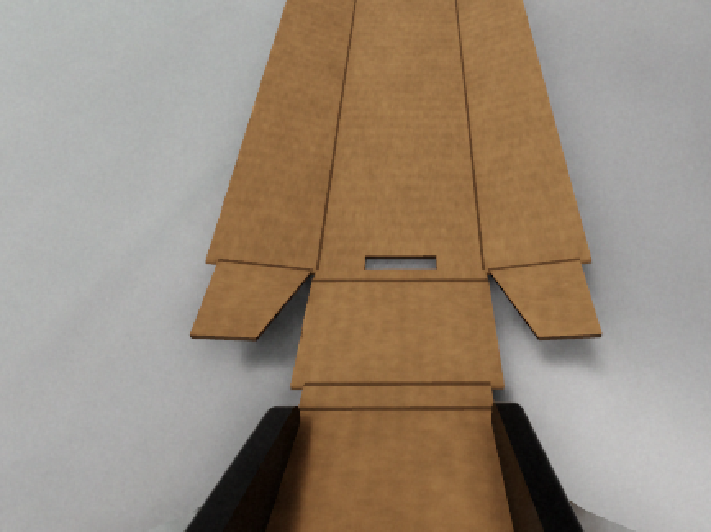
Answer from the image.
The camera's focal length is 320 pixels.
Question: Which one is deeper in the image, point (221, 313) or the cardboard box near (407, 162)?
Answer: The cardboard box near (407, 162)

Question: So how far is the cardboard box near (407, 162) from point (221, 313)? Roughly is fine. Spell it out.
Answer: Eight centimetres

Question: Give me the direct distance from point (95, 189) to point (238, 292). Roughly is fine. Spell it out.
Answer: Eight centimetres

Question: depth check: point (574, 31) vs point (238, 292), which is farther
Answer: Point (574, 31)

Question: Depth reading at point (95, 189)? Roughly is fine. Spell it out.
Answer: Fourteen centimetres

